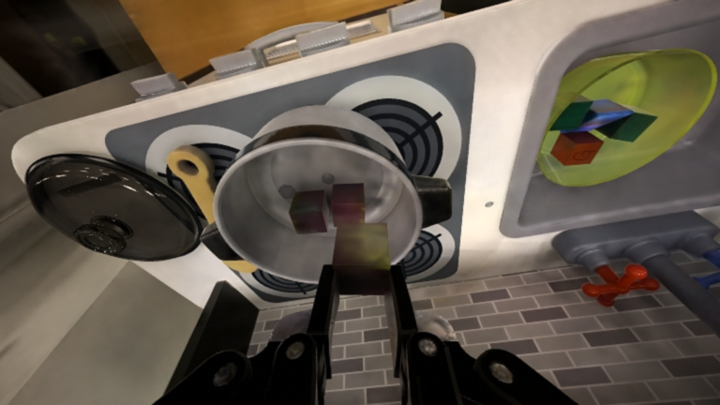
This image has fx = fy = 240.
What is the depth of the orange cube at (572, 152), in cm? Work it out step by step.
Physical size ~ 4.0 cm
Opposite edges: (564, 165), (586, 131)
Size in the image = sqrt((586 - 564)**2 + (165 - 131)**2) = 40 px
Distance = focal length * physical size / size in the image = 240 * 4.0 / 40 = 24.0 cm
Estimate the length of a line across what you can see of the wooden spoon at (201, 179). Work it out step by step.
Physical size ~ 2.5 cm
Opposite edges: (188, 189), (214, 170)
Size in the image = sqrt((214 - 188)**2 + (189 - 170)**2) = 32 px
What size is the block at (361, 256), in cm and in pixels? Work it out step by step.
Physical size ~ 3.5 cm
Opposite edges: (361, 223), (361, 295)
Size in the image = 295 - 223 = 72 px
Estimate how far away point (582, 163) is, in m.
0.243
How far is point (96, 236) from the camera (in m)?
0.182
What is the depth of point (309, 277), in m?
0.187
